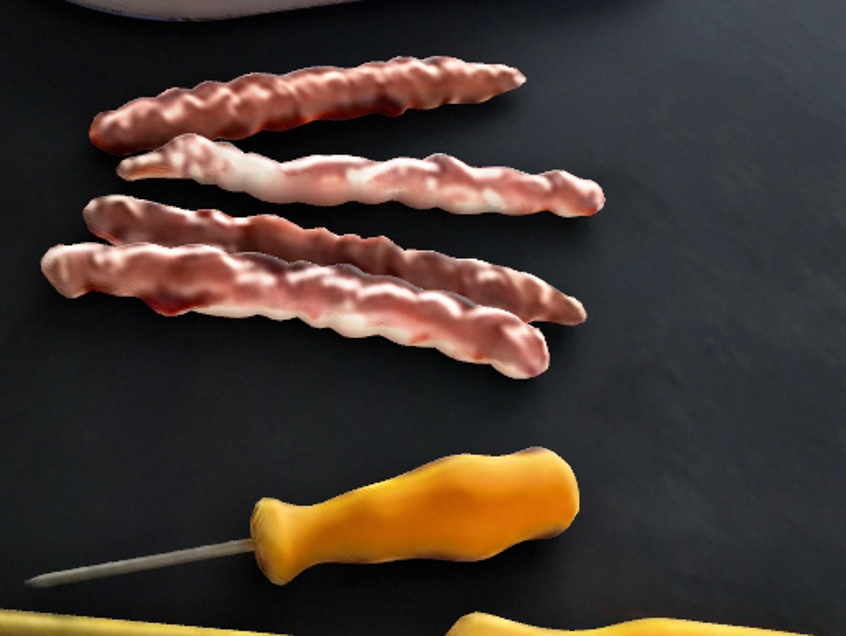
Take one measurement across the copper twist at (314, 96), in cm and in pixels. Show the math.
Real span: about 12.5 cm
Opposite edges: (90, 129), (512, 67)
Span in the image = sqrt((512 - 90)^2 + (129 - 67)^2) = 427 px
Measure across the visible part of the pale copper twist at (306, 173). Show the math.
Real span: about 13.1 cm
Opposite edges: (126, 159), (603, 197)
Span in the image = sqrt((603 - 126)^2 + (197 - 159)^2) = 479 px
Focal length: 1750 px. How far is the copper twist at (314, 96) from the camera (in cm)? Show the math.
Depth = focal length * real span / span in the image = 1750 * 12.5 / 427 = 51.2 cm
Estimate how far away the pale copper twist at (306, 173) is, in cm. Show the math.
Depth = focal length * real span / span in the image = 1750 * 13.1 / 479 = 47.9 cm
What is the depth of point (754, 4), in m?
0.560
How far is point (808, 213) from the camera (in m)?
0.494
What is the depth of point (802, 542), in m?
0.416
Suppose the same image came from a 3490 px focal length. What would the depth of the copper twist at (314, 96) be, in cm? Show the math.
Depth = focal length * real span / span in the image = 3490 * 12.5 / 427 = 102.2 cm
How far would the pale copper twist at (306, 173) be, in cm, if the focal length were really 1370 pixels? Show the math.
Depth = focal length * real span / span in the image = 1370 * 13.1 / 479 = 37.5 cm
